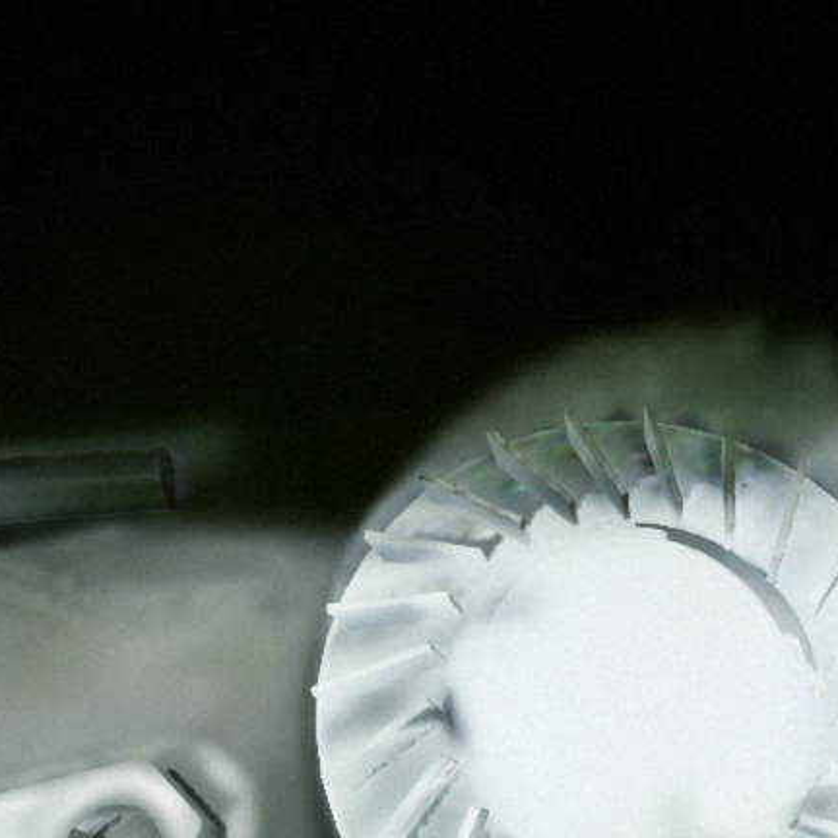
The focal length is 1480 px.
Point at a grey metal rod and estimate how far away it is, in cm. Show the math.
Location: (28, 501)
Edge pixels: (32, 456), (37, 519)
Apparent size = √((37 - 32)² + (519 - 456)²) = 63 px
Real size ≈ 1.2 cm
Distance from the camera = focal length · real size / apparent size = 1480 · 1.2 / 63 = 28.2 cm
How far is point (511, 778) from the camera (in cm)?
24.7
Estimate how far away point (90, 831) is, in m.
0.26
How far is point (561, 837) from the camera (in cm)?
24.5
